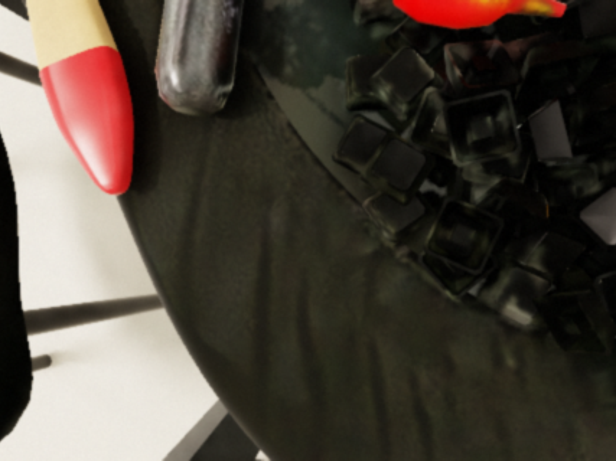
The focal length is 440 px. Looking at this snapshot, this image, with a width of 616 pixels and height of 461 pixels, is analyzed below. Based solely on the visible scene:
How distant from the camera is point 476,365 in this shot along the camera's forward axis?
141 mm

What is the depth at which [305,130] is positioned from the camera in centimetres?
15.0

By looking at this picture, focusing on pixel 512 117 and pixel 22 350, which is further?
pixel 22 350

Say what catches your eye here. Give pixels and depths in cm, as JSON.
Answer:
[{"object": "wooden paintbrush", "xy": [90, 114], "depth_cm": 14.7}]

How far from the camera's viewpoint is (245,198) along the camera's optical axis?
15.3 centimetres

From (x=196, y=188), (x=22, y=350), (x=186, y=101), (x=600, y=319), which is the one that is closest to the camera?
(x=600, y=319)

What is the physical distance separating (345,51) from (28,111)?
27.53 inches

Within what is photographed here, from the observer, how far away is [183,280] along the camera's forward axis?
15.6 cm

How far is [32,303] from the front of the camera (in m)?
0.669

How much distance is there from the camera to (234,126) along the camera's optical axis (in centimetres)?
15.3

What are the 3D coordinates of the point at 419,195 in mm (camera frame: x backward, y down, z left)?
(-138, -11, -35)

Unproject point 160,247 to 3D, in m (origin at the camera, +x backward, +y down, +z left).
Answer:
(-0.158, 0.006, 0.053)

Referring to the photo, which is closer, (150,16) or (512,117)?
(512,117)

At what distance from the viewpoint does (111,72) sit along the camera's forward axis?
0.484 feet

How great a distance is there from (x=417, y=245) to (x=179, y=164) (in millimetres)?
88

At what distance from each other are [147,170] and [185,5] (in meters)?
0.058

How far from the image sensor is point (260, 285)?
151 mm

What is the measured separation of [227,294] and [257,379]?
3.1 centimetres
